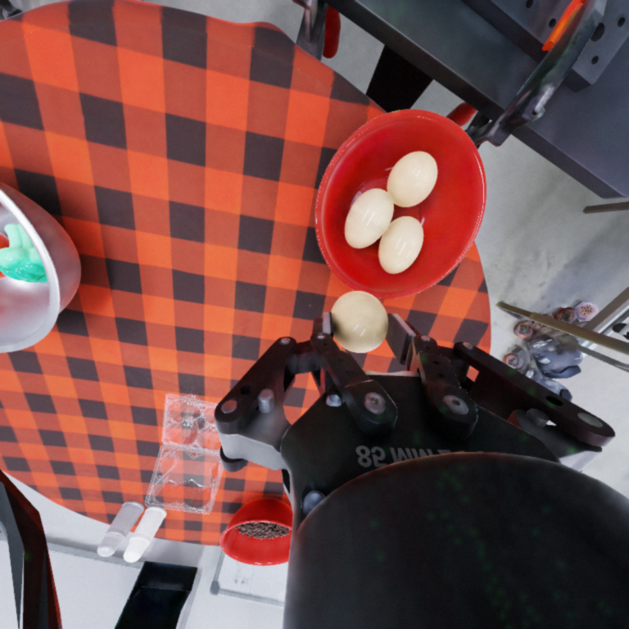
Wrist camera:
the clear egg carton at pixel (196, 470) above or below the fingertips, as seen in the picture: Below.
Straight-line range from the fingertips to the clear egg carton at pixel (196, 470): 43.7cm.
